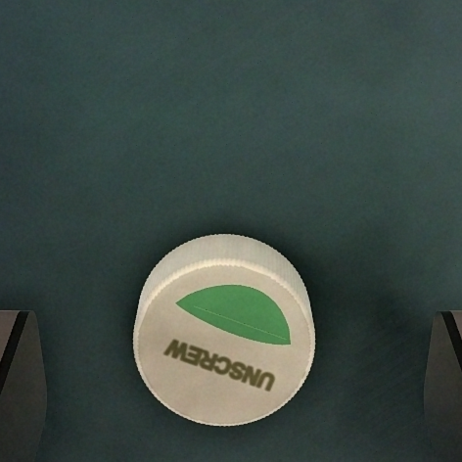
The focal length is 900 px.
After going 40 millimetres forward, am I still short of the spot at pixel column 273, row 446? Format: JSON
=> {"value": false}
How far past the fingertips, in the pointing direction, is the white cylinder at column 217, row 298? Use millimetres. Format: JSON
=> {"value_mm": 11}
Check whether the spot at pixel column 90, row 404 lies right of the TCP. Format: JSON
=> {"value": false}
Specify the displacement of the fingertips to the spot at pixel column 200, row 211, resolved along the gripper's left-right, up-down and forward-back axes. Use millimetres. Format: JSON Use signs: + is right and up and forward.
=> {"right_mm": -6, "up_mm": 11, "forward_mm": 28}
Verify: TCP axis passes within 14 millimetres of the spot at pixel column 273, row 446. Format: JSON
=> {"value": false}
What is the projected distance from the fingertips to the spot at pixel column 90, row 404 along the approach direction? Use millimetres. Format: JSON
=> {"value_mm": 18}
